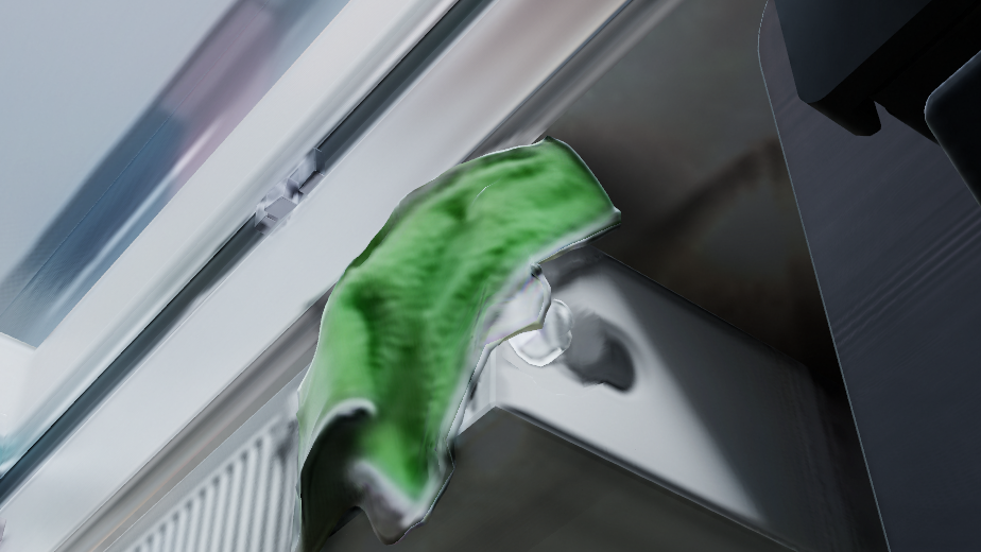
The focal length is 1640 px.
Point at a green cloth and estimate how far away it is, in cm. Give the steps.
Position in the image: (445, 299)
Edge pixels: (292, 540), (554, 138)
Apparent span = √((554 − 292)² + (540 − 138)²) = 480 px
Real span ≈ 19.6 cm
Distance from the camera = focal length × real span / apparent span = 1640 × 19.6 / 480 = 67.0 cm
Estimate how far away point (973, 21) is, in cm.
26.2
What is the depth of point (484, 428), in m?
0.604
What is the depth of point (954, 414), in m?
0.414
